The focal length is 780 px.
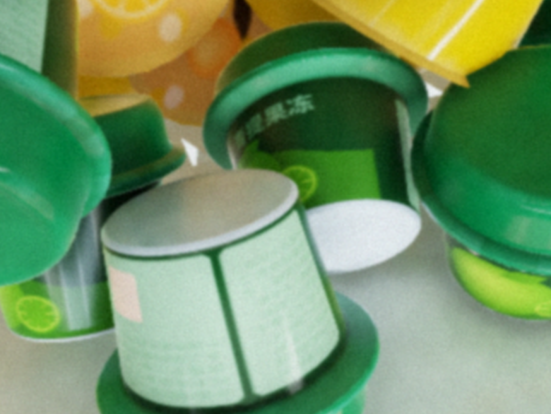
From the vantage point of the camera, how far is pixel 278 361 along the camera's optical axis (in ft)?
0.47

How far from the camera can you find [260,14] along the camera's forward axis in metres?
0.21

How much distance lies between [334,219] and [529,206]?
1.71 inches

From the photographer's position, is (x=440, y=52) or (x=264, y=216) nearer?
(x=264, y=216)

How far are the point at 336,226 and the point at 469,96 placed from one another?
4.2 centimetres

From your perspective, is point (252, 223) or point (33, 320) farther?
point (33, 320)

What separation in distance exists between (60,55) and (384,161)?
0.08m

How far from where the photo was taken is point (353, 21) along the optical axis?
169 mm

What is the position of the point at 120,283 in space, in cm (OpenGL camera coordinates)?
(-2.9, -1.4, -14.3)

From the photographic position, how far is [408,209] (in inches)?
7.06

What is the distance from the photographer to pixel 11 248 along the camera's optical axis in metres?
0.13

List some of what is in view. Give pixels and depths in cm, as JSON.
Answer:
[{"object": "green cup", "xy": [254, 401], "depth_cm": 14.2}]

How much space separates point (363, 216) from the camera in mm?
179

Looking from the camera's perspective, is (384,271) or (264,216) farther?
(384,271)

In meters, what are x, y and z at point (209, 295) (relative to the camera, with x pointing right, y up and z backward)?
(-0.012, -0.015, -0.136)

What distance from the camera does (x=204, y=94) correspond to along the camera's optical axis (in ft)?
0.71

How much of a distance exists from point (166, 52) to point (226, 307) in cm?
8.4

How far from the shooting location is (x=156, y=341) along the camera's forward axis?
0.14 metres
